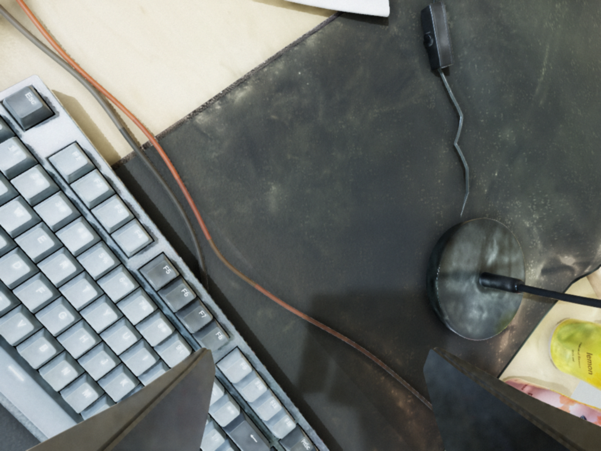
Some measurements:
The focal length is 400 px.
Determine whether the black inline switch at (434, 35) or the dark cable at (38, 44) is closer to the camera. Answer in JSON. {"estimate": "dark cable"}
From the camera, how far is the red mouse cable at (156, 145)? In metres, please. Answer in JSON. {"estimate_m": 0.281}
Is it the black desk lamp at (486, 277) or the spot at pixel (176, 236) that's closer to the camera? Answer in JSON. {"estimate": "spot at pixel (176, 236)"}
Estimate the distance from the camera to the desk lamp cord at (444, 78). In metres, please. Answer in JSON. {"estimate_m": 0.382}
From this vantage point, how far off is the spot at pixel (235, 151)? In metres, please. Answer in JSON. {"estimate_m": 0.308}
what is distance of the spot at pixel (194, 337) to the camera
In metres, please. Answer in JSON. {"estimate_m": 0.281}
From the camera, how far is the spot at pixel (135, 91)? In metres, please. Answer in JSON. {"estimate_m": 0.282}
